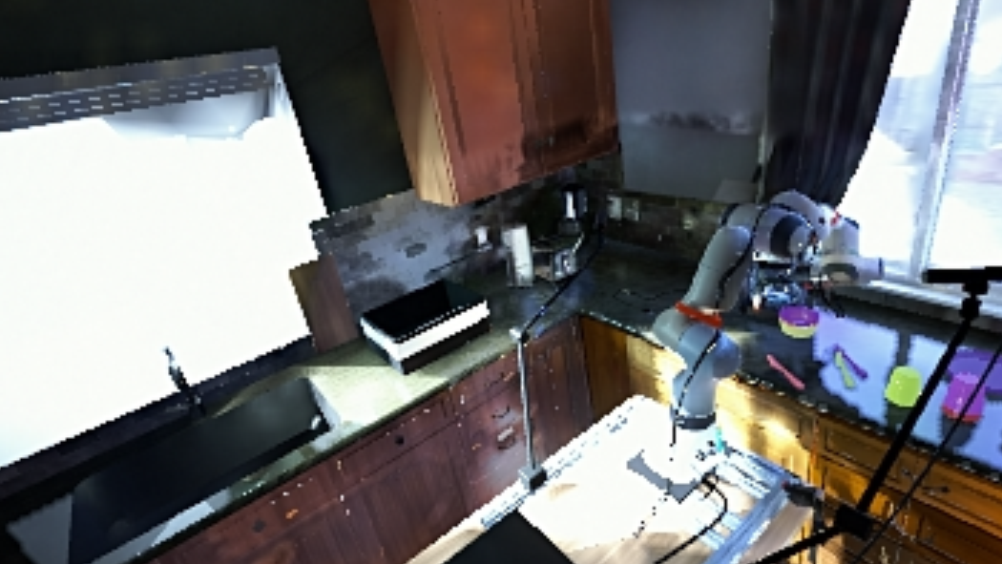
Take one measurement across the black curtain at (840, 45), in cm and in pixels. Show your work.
Real size ≈ 37.9 cm
Edges: (770, 24), (892, 61)
Apparent size = √((892 - 770)² + (61 - 24)²) = 127 px
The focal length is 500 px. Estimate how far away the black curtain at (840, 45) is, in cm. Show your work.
Distance from the camera = focal length × real size / apparent size = 500 × 37.9 / 127 = 149.2 cm
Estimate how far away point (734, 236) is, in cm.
116.3
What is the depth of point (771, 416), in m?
1.547
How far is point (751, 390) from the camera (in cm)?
156.6
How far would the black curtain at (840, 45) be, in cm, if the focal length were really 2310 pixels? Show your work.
Distance from the camera = focal length × real size / apparent size = 2310 × 37.9 / 127 = 689.4 cm
